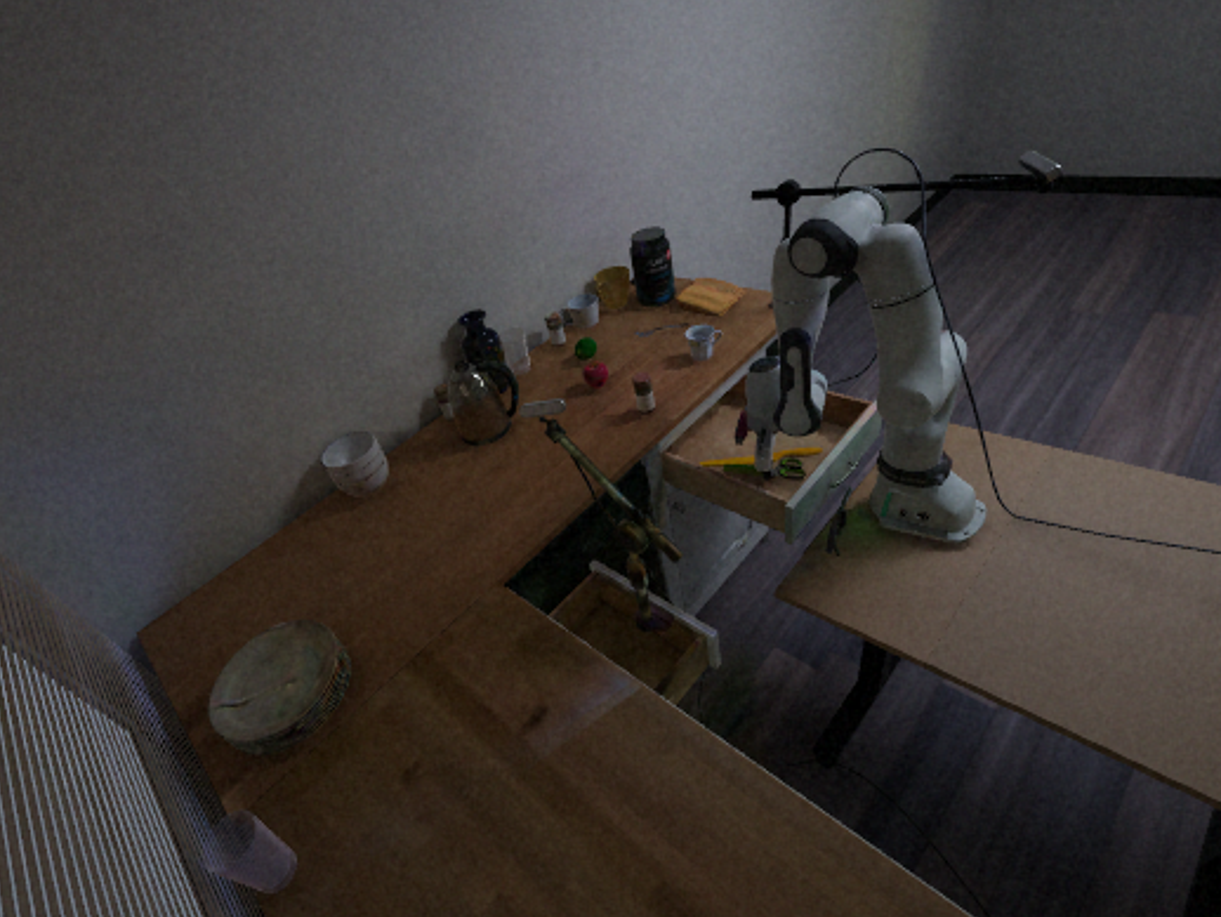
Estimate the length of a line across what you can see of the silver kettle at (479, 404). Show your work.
True size: about 19.4 cm
Edge pixels: (452, 414), (518, 392)
Apparent size = sqrt((518 - 452)^2 + (414 - 392)^2) = 70 px
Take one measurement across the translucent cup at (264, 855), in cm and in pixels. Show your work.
True size: about 14.8 cm
Edge pixels: (210, 834), (296, 868)
Apparent size = sqrt((296 - 210)^2 + (868 - 834)^2) = 92 px
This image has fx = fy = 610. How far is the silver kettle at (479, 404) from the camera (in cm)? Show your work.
Distance = focal length * true size / apparent size = 610 * 19.4 / 70 = 169.1 cm
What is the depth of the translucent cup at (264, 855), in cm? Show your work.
Distance = focal length * true size / apparent size = 610 * 14.8 / 92 = 98.1 cm
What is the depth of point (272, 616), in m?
1.439
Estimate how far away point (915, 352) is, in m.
1.107
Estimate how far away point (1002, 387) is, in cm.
275.4
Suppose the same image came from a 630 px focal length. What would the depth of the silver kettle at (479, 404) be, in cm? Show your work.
Distance = focal length * true size / apparent size = 630 * 19.4 / 70 = 174.6 cm
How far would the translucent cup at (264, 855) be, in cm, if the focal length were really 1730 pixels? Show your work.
Distance = focal length * true size / apparent size = 1730 * 14.8 / 92 = 278.3 cm
